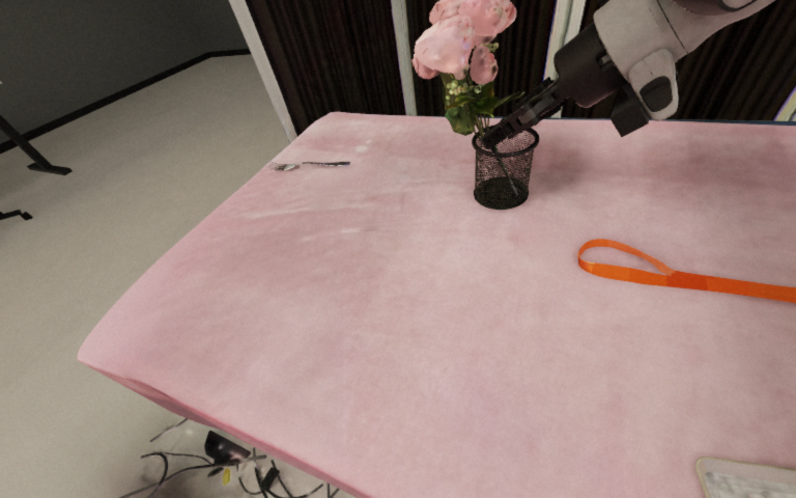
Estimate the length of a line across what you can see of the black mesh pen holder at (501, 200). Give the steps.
Actual span ~ 7.7 cm
Opposite edges: (474, 170), (530, 168)
Span in the image = sqrt((530 - 474)**2 + (170 - 168)**2) = 56 px
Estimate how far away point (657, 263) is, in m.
0.380
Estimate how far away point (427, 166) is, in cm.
62.0
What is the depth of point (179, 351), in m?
0.410
